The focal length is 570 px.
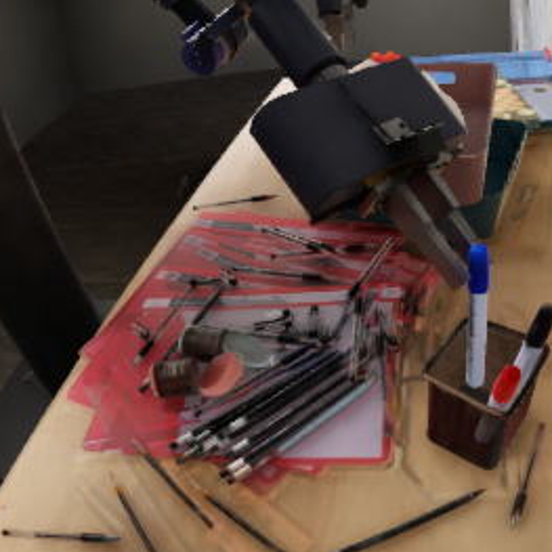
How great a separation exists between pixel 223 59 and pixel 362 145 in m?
0.669

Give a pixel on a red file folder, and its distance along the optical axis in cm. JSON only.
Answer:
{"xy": [145, 427], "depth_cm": 54.9}

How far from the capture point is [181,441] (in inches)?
20.34

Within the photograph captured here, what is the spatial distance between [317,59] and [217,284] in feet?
1.113

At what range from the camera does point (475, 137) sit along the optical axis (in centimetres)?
70.5

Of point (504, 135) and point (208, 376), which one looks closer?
point (208, 376)

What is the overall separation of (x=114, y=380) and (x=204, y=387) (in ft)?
0.413

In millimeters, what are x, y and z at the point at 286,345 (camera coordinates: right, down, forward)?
(10, 71, 590)

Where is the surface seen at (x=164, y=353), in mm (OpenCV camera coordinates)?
(-123, 86, 622)

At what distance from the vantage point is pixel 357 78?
418mm

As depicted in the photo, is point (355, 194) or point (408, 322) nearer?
point (355, 194)

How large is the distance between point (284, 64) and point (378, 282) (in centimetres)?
28.2

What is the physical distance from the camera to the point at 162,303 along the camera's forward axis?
2.256 ft

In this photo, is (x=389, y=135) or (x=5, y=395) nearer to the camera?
(x=389, y=135)

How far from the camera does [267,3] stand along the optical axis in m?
0.439

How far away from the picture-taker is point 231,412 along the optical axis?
0.529m

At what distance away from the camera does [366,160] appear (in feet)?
1.275

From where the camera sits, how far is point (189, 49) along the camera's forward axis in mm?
953
